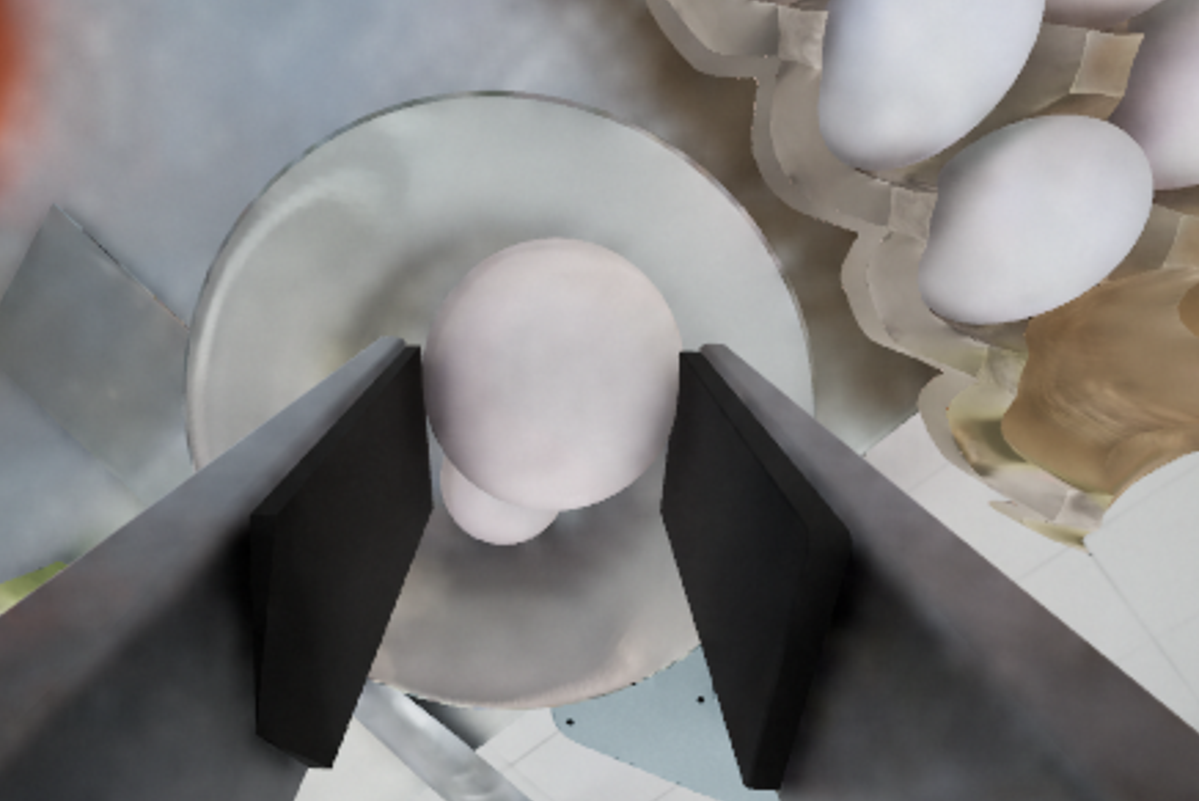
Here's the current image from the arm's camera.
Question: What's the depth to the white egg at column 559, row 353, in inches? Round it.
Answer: 3 in

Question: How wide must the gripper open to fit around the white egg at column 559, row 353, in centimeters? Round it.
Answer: 4 cm

